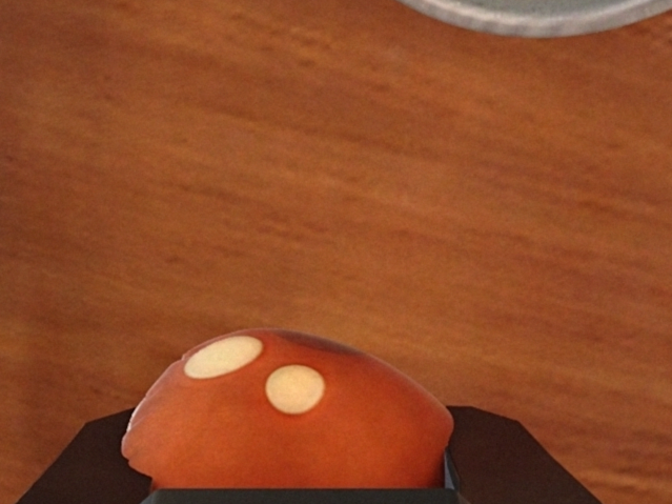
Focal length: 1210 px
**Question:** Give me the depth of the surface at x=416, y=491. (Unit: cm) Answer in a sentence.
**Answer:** I'd say 10.3 centimeters.

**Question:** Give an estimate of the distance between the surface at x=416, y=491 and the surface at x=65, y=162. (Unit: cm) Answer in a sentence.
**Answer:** It comes to 13.6 centimeters.

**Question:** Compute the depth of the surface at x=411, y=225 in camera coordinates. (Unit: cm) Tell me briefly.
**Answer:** Roughly 22.5 centimeters from the viewpoint.

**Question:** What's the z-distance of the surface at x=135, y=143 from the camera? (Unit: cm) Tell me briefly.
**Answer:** Roughly 21.9 centimeters from the viewpoint.

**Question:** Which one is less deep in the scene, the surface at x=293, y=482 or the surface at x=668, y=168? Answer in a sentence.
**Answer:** It's the surface at x=293, y=482.

